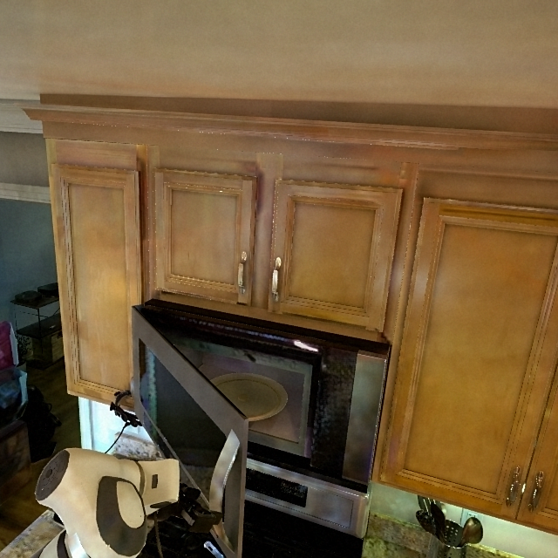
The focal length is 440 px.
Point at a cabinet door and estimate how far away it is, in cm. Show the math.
Position in the image: (213, 235)
Edge pixels: (199, 297), (205, 172)
Apparent size = sqrt((205 - 199)**2 + (297 - 172)**2) = 125 px
Real size ~ 36.9 cm
Distance from the camera = focal length * real size / apparent size = 440 * 36.9 / 125 = 129.9 cm
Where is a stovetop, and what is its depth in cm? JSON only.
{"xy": [330, 552], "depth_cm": 160.7}
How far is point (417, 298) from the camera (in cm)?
112.3
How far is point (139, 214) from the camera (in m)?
1.359
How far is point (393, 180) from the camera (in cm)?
108.9
